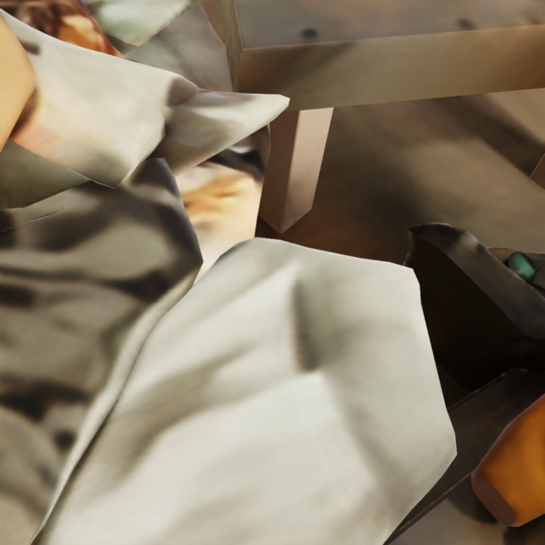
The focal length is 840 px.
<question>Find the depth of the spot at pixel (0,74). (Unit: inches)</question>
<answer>14.6</answer>
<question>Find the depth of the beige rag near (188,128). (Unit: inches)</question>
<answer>16.9</answer>
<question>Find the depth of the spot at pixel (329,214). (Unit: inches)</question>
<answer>38.7</answer>
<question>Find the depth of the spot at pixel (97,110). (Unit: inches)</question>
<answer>15.8</answer>
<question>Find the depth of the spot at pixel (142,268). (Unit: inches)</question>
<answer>15.2</answer>
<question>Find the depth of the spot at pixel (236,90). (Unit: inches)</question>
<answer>23.8</answer>
